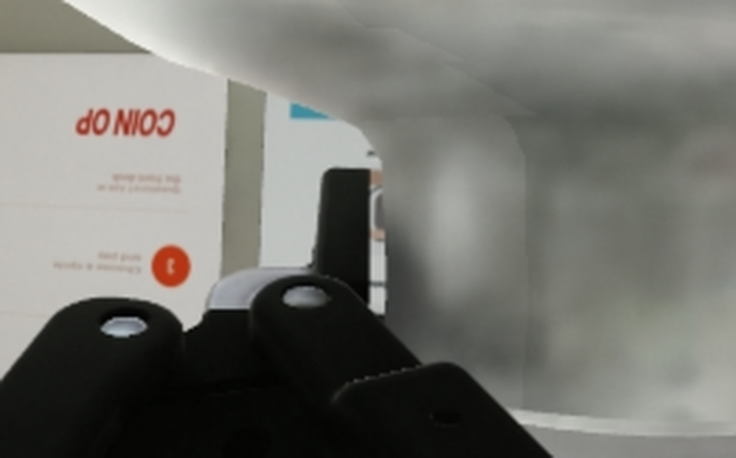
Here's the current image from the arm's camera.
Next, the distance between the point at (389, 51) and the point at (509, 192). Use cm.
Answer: Approximately 2.6 cm
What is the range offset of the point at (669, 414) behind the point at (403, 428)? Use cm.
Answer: Approximately 3.2 cm
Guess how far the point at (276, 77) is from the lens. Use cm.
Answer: Approximately 12.5 cm
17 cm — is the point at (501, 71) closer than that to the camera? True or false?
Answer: True
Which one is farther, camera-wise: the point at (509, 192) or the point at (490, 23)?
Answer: The point at (509, 192)
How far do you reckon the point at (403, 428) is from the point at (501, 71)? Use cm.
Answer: Approximately 3.8 cm
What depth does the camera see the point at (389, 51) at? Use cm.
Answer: Approximately 10.8 cm
